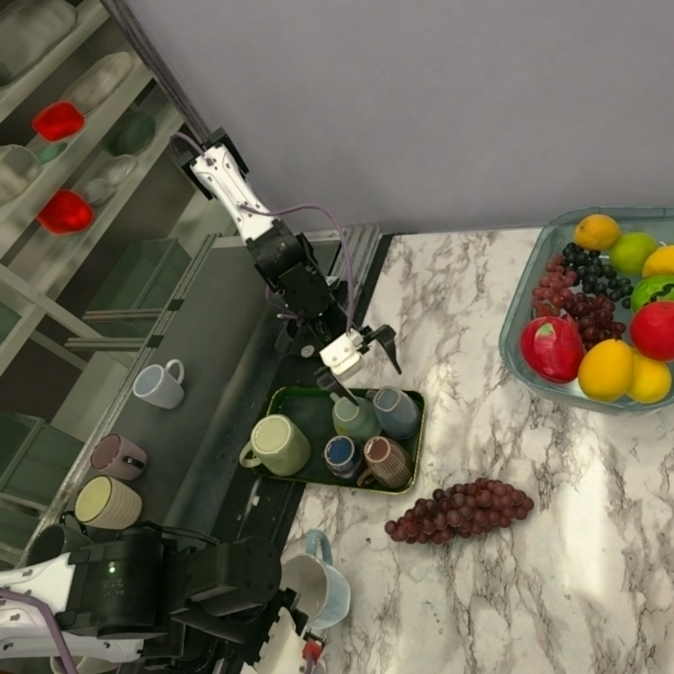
What's the distance to the brown mug at [383, 451] from the camera position? [m] Roughly is fine. Just the number.

0.69

What's the distance to the dark red grapes at [451, 510] from the camera position? [m] Roughly is fine. Just the number.

0.64

What's the distance to the cream mug at [116, 505] from the camera position? [m] Roughly is fine. Just the number.

0.86

What's the distance to the red dragon fruit at [542, 347] from the camera position? [m] Roughly is fine. Just the number.

0.67

What's the distance to the white mug at [168, 395] from the camera position? [m] Roughly is fine. Just the number.

1.00

What's the distance to the grey blue mug at [403, 408] from the camera position? [m] Roughly is fine. Just the number.

0.73

